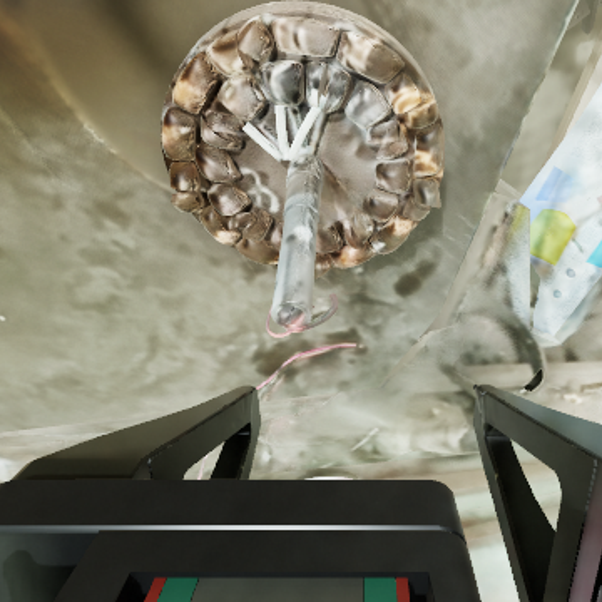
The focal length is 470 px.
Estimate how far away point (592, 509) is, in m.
0.08
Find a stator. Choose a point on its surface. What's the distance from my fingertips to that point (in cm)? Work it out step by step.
Where the fingertips would meet: pixel (367, 402), depth ≈ 14.8 cm
Stator: pixel (350, 158), depth ≈ 23.7 cm
Forward = object depth − fingertip depth = 23.7 − 14.8 = 8.9 cm
Right of the fingertips ≈ -0.7 cm
Down from the fingertips ≈ -10.4 cm
Straight-line distance = √(forward² + right² + down²) = √(8.9² + (-0.7)² + (-10.4)²) = 13.7 cm
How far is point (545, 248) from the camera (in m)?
0.81
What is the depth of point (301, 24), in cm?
18.8
